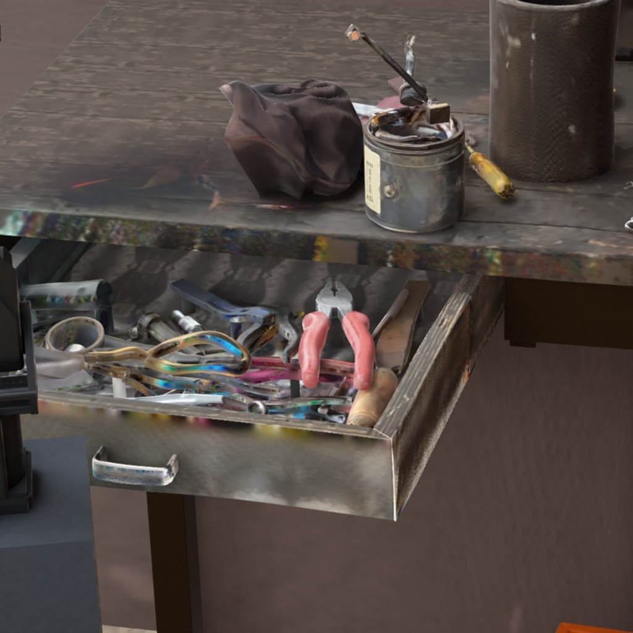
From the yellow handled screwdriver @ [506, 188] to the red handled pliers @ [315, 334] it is 0.22 m.
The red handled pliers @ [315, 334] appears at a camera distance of 1.87 m.
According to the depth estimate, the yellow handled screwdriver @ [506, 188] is 1.96 m from the camera.
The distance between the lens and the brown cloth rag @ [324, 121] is 1.98 m.
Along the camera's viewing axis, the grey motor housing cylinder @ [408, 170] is 1.88 m out.
